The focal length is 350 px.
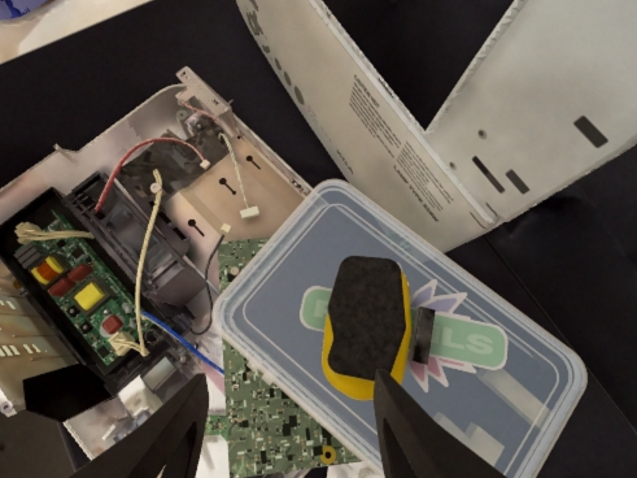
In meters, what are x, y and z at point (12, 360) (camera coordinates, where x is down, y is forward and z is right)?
(0.080, 0.222, -0.202)

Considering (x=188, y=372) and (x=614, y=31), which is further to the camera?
(x=188, y=372)

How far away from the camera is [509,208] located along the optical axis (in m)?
0.17

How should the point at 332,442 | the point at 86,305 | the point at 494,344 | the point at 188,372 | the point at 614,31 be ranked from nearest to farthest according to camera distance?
the point at 614,31 → the point at 494,344 → the point at 332,442 → the point at 86,305 → the point at 188,372

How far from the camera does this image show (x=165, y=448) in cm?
8.5

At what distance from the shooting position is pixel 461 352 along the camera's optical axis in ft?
0.58

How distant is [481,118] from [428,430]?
0.13m

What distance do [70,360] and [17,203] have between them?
134 millimetres

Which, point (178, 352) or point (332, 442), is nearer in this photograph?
point (332, 442)

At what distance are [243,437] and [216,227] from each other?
13.7 cm

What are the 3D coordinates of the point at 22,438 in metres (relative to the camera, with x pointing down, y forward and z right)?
(0.222, 0.373, -0.331)

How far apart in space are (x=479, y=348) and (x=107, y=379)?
0.28 metres

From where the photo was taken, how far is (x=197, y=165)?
0.877ft

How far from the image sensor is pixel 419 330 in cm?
16.1

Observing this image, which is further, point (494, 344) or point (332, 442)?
point (332, 442)

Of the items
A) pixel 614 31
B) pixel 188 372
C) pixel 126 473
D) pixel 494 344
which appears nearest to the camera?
pixel 126 473

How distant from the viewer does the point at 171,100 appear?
32.3 cm

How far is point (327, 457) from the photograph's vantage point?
211mm

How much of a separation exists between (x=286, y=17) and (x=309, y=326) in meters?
0.23

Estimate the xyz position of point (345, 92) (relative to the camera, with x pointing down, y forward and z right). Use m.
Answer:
(-0.098, 0.239, 0.018)

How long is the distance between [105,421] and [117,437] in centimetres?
1.8

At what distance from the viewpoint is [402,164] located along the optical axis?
8.76 inches

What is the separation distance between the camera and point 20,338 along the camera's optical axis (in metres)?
0.24
